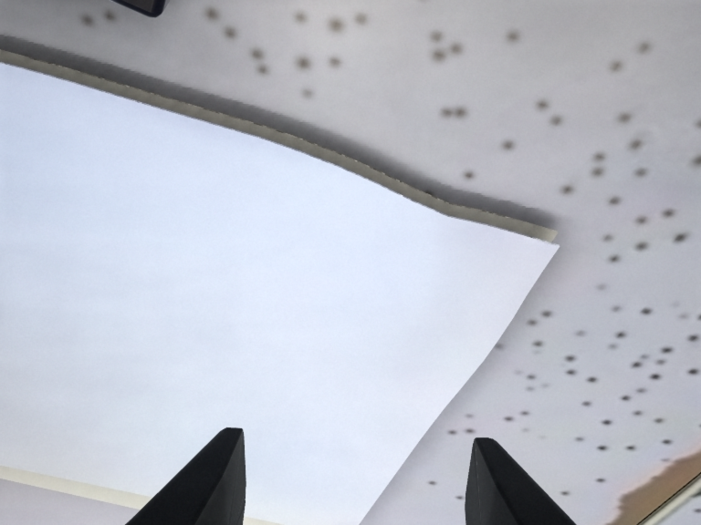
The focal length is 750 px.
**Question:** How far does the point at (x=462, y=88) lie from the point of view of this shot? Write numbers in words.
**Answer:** one hundred thirty-eight millimetres

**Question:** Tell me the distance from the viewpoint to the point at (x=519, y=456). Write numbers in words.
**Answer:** two hundred twenty-one millimetres

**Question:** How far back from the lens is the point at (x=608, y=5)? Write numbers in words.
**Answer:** one hundred twenty-four millimetres

